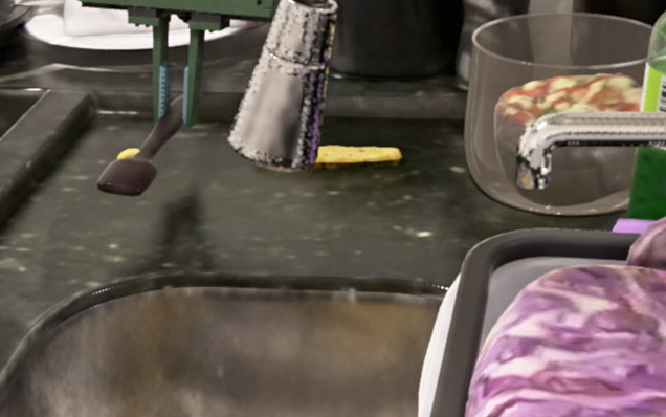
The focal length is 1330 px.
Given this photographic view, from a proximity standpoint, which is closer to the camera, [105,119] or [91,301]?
[91,301]

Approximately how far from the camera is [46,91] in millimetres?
1224

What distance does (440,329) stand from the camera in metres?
0.396

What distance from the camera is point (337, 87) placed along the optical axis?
3.966 ft

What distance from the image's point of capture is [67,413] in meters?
0.890

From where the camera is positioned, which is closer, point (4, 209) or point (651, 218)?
point (651, 218)

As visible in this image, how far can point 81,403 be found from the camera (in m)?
0.900

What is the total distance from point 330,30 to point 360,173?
0.490 metres

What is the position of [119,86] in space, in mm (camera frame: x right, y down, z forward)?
(-195, -112, 1225)

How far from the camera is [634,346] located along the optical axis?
1.123ft

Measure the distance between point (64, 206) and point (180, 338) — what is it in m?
0.163

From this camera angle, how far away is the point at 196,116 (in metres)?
1.073

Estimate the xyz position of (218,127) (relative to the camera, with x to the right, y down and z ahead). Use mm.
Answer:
(-101, -71, 1173)

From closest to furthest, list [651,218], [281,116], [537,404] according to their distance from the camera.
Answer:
1. [537,404]
2. [281,116]
3. [651,218]

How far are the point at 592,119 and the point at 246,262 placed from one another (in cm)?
45.5

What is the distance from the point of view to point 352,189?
1035mm

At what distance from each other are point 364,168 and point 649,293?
71.1cm

